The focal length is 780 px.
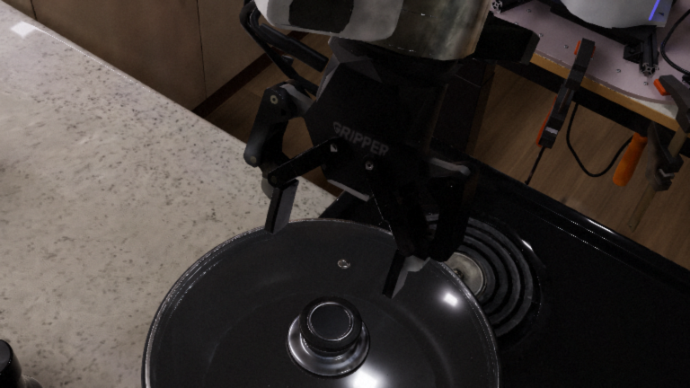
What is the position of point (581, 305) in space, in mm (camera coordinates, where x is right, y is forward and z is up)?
(220, 727, -104)

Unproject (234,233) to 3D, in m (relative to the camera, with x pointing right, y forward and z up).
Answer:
(-0.116, 0.815, -0.042)

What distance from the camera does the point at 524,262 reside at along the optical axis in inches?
29.23

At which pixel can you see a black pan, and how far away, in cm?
(145, 352), 57.9 cm

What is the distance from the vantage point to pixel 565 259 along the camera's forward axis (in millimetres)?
760

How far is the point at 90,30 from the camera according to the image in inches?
60.82

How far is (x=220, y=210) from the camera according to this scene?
0.83 metres

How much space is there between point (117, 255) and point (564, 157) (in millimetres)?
1587

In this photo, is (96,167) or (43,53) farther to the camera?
(43,53)

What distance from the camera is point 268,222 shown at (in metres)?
0.53

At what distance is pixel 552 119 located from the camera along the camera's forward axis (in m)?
1.11

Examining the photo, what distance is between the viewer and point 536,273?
744mm

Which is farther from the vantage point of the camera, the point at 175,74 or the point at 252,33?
the point at 175,74

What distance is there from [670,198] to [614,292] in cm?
145.6

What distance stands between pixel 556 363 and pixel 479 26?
0.38 meters

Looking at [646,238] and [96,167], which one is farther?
[646,238]

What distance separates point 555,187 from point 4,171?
1523 mm

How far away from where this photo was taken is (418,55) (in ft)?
1.33
